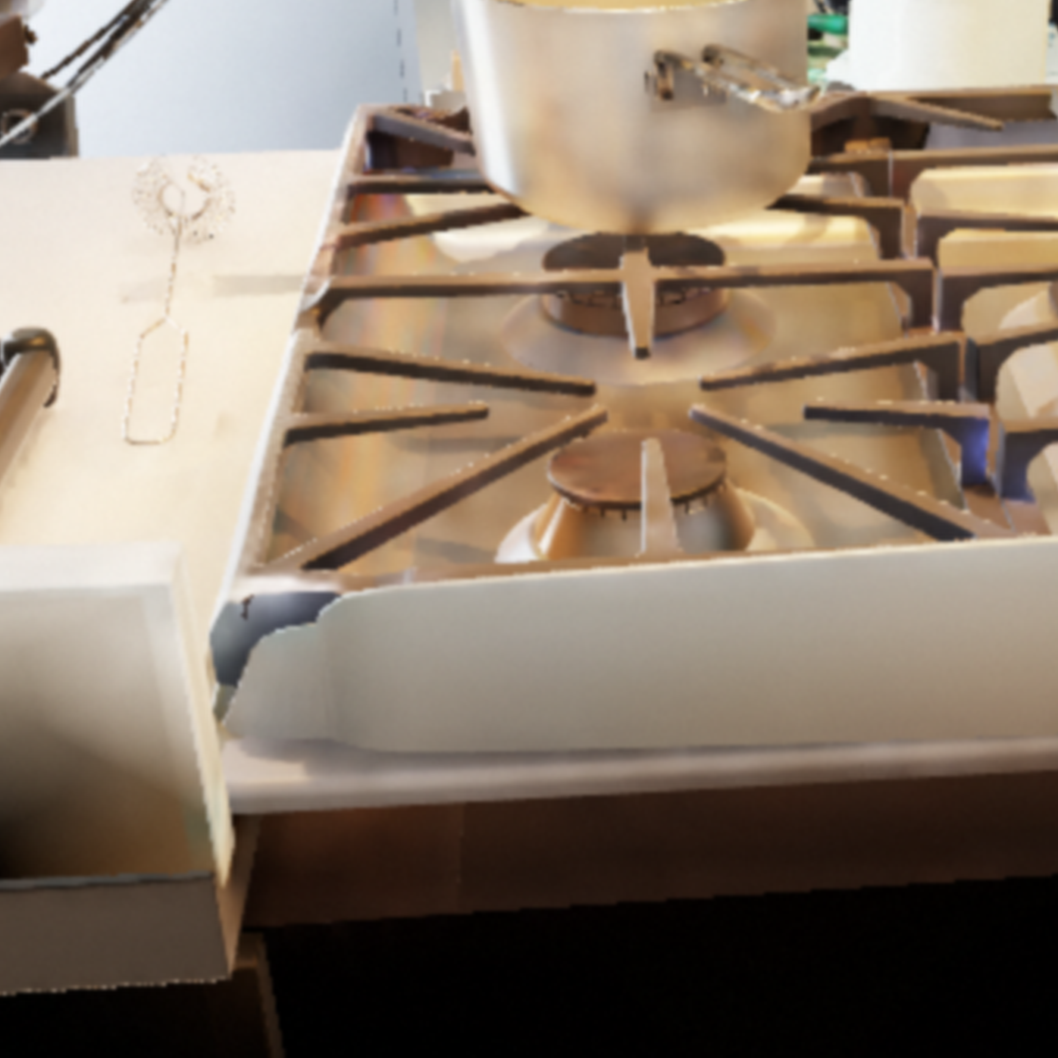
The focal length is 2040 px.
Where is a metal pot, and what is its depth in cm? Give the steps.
Position in the image: (671, 51)
Opposite edges: (463, 81), (807, 65)
Size in the image = √((807 − 463)² + (81 − 65)²) = 344 px
Real size ≈ 15.5 cm
Depth = focal length × real size / size in the image = 2040 × 15.5 / 344 = 91.9 cm
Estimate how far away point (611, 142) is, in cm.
89.5
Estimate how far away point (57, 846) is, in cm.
61.0
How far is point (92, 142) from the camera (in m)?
2.239
